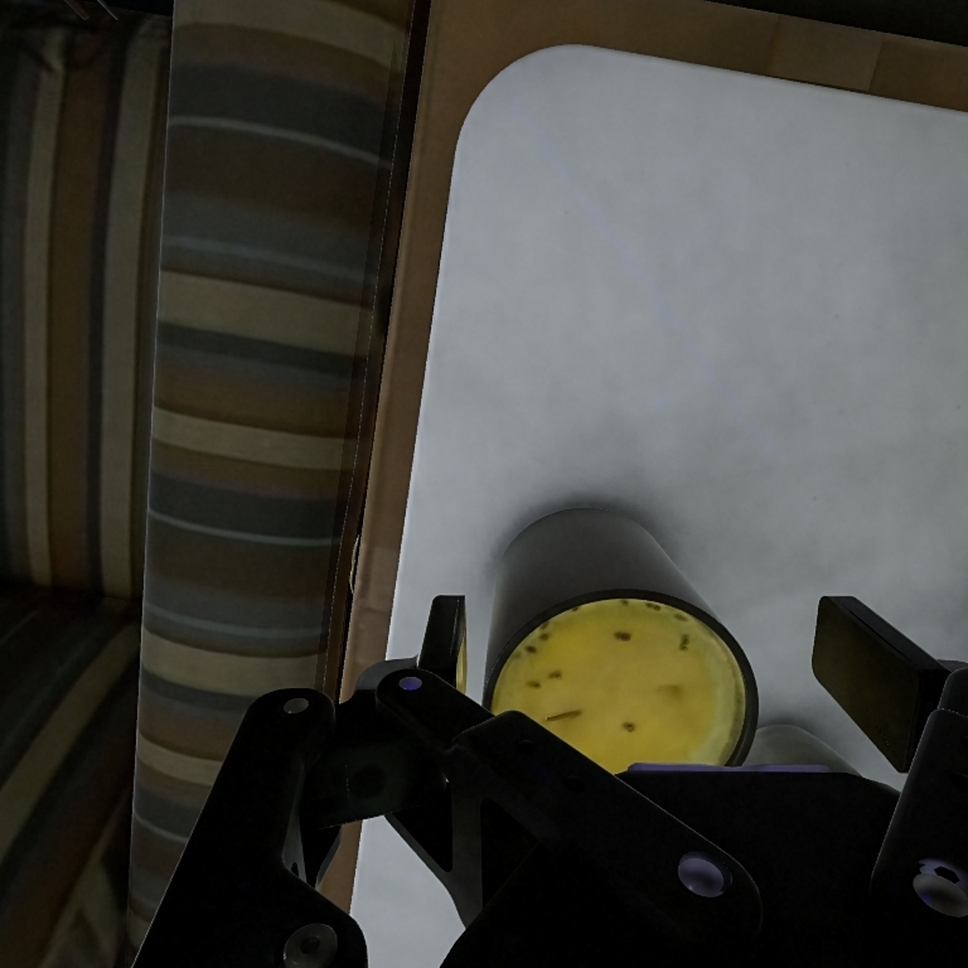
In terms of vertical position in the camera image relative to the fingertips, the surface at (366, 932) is further down.
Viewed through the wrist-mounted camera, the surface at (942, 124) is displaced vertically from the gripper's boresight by 147 millimetres up.
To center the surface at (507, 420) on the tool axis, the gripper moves 29 millimetres left and 29 millimetres up.
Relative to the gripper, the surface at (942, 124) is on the right.
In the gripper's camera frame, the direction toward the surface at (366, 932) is down.
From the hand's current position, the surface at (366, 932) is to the left.
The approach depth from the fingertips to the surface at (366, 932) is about 125 millimetres.
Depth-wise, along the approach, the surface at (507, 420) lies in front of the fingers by 127 millimetres.
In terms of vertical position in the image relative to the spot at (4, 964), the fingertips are further up.
